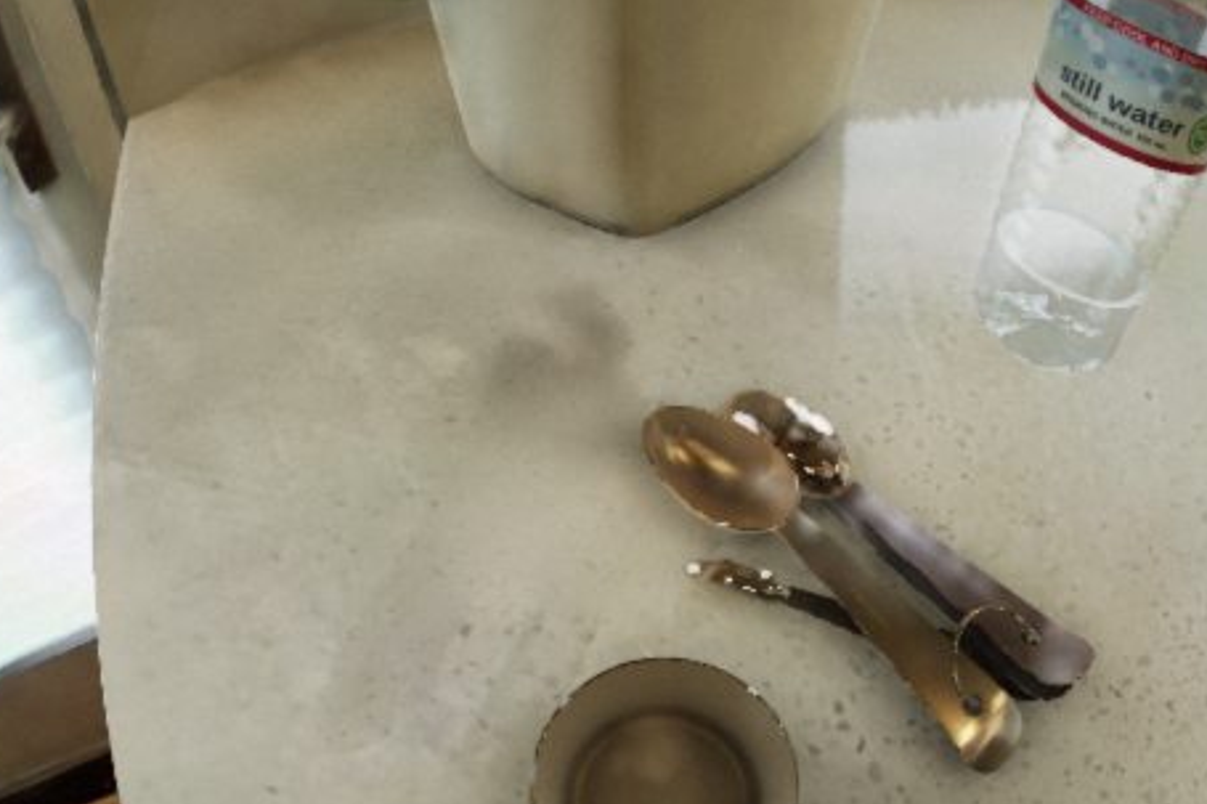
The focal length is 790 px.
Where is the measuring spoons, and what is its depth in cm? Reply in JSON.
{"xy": [770, 465], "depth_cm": 23.0}
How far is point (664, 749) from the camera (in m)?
0.183
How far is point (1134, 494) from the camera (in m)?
0.245
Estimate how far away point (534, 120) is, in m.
0.275
